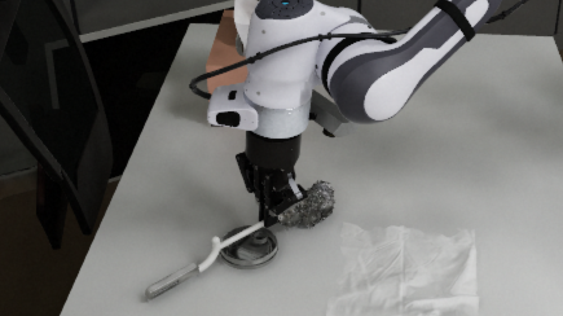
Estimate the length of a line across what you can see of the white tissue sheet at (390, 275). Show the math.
Actual span: about 18.8 cm
Edges: (343, 273), (476, 280)
Span in the image = sqrt((476 - 343)^2 + (280 - 273)^2) = 133 px
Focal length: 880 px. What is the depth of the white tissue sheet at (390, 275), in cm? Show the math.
Depth = focal length * actual span / span in the image = 880 * 18.8 / 133 = 124.4 cm
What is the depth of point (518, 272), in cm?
126.3
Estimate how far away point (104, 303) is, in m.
1.17
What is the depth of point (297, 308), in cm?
117.7
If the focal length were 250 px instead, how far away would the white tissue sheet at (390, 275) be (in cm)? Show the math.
Depth = focal length * actual span / span in the image = 250 * 18.8 / 133 = 35.3 cm
